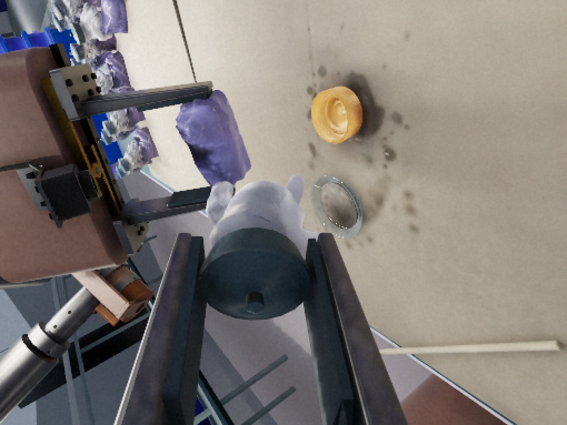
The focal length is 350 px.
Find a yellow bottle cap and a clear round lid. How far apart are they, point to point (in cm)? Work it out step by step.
Yellow bottle cap: pixel (339, 114), depth ≈ 21.9 cm
Clear round lid: pixel (336, 194), depth ≈ 25.5 cm
Gap in the image plane ≈ 4.8 cm
Depth gap = 25.5 − 21.9 = 3.6 cm
Distance = √(gap in the image plane² + depth gap²) = √(4.8² + 3.6²) = 6.0 cm
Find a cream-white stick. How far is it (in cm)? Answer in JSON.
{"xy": [496, 346], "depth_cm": 19.1}
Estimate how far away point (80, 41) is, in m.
0.486
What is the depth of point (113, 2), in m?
0.461
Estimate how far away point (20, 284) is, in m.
0.405
